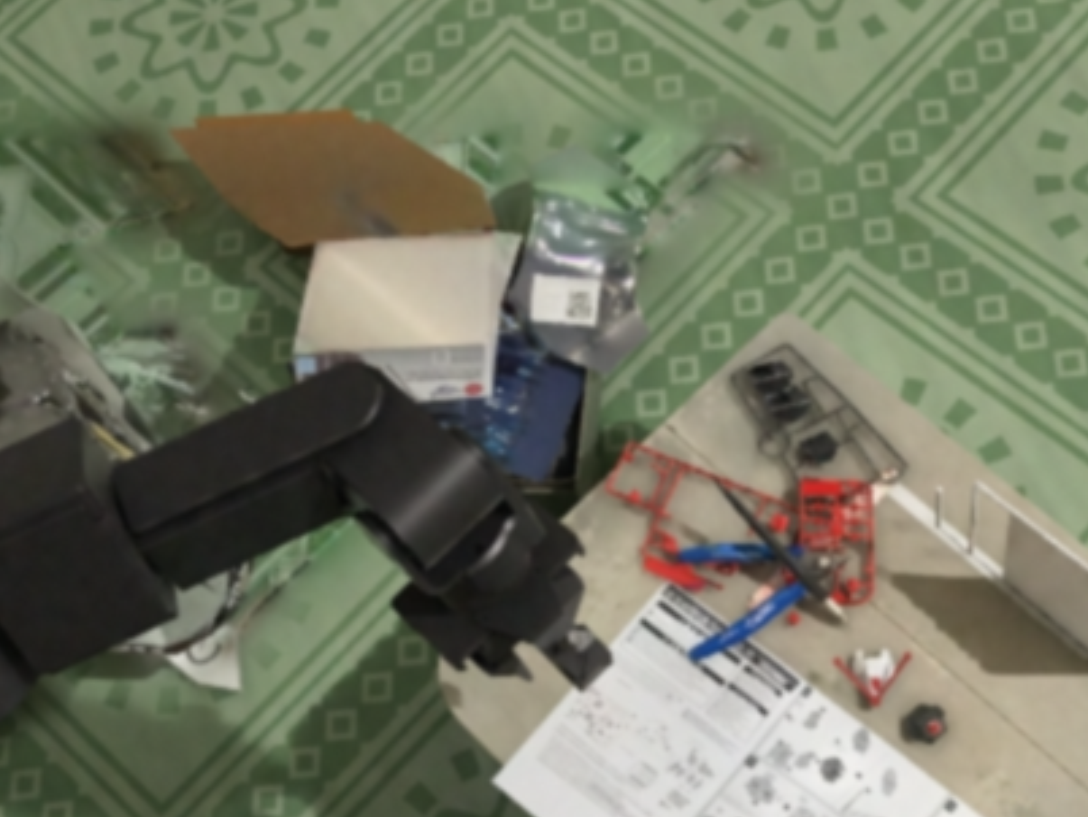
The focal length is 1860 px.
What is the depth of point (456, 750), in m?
1.501
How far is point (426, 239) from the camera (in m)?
1.573
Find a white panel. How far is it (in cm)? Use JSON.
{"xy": [1062, 593], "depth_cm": 118.7}
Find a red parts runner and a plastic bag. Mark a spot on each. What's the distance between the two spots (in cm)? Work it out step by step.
Red parts runner: pixel (677, 572), depth ~ 128.3 cm
Plastic bag: pixel (588, 225), depth ~ 157.5 cm
Offset across the image ~ 29.7 cm
Depth offset = 157.5 - 128.3 = 29.2 cm
Distance = sqrt(offset across the image**2 + depth offset**2) = sqrt(29.7**2 + 29.2**2) = 41.7 cm
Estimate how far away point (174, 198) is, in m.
1.748
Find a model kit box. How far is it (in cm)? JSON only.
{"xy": [442, 353], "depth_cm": 140.0}
